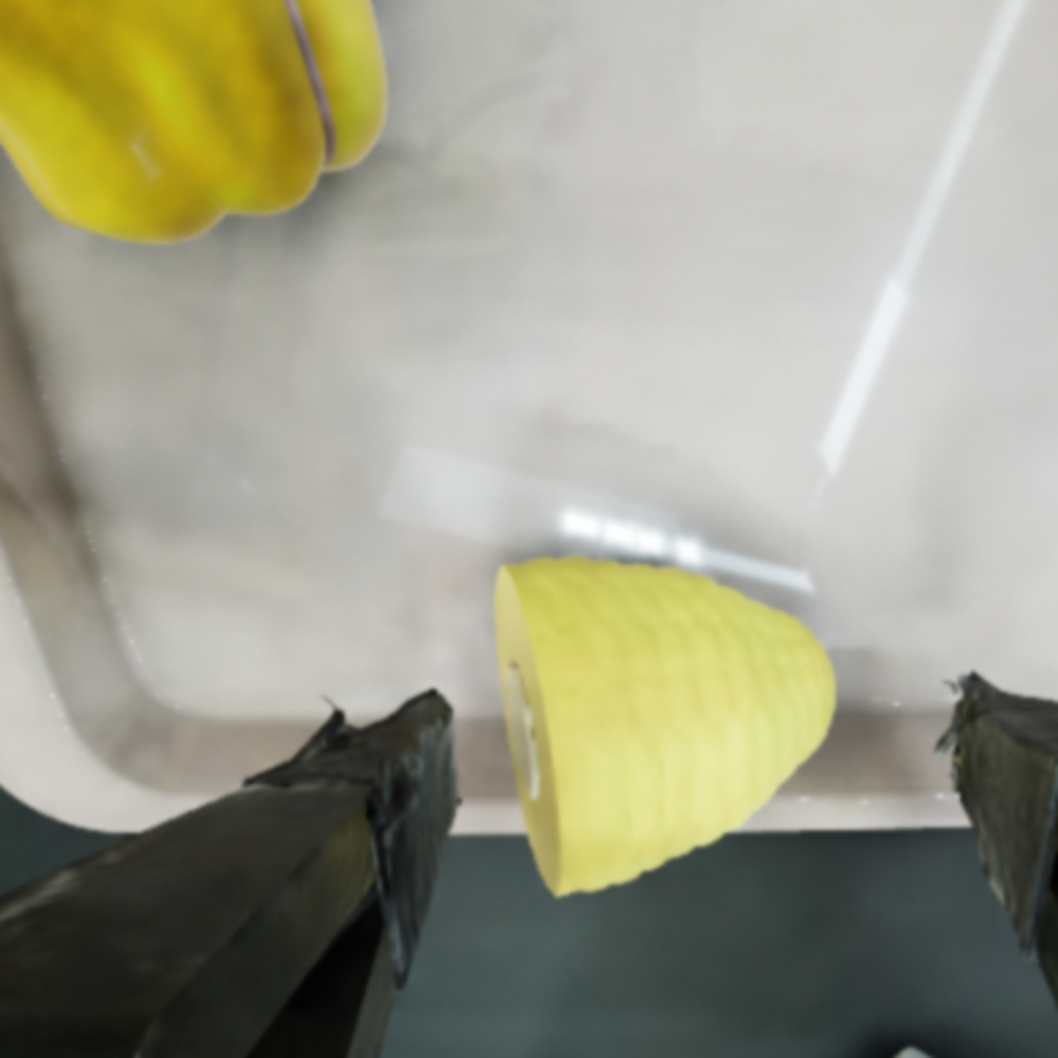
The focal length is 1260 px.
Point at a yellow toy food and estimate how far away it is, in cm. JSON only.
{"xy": [636, 679], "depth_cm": 12.9}
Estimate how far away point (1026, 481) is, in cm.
15.2
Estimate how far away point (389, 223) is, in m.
0.137
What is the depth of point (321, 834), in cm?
10.2
